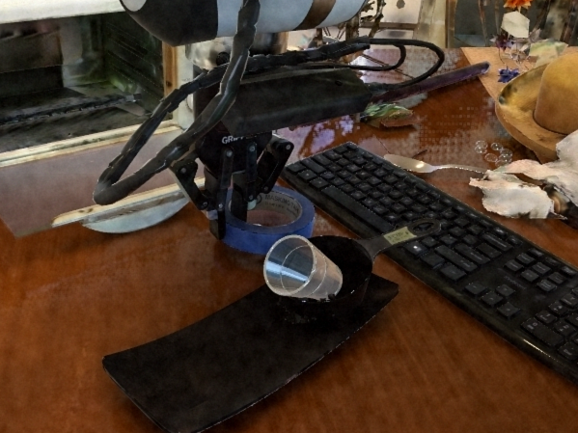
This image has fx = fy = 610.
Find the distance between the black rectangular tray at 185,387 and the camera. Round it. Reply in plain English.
The camera sees the black rectangular tray at 185,387 at a depth of 18 inches.
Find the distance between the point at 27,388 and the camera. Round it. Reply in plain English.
The camera sees the point at 27,388 at a depth of 19 inches.
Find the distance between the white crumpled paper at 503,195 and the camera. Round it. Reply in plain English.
The camera sees the white crumpled paper at 503,195 at a depth of 30 inches.
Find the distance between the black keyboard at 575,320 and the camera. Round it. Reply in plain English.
The camera sees the black keyboard at 575,320 at a depth of 22 inches.
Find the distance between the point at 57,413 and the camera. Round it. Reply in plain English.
The camera sees the point at 57,413 at a depth of 18 inches.
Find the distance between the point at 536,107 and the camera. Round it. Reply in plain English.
The camera sees the point at 536,107 at a depth of 38 inches.
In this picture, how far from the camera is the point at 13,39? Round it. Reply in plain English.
Looking through the camera, the point at 13,39 is about 34 inches away.
